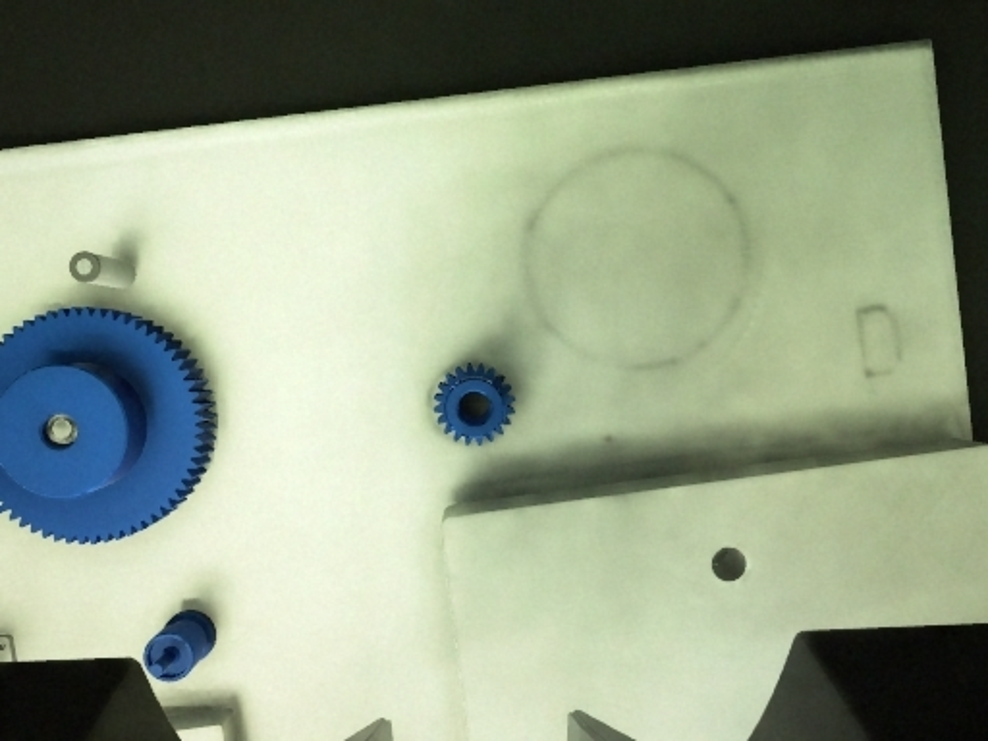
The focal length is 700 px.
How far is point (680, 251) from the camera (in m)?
0.196
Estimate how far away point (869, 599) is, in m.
0.186
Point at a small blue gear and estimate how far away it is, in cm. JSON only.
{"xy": [477, 427], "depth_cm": 17.5}
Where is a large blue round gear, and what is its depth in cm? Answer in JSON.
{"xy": [136, 381], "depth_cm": 18.3}
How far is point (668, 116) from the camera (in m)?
0.194
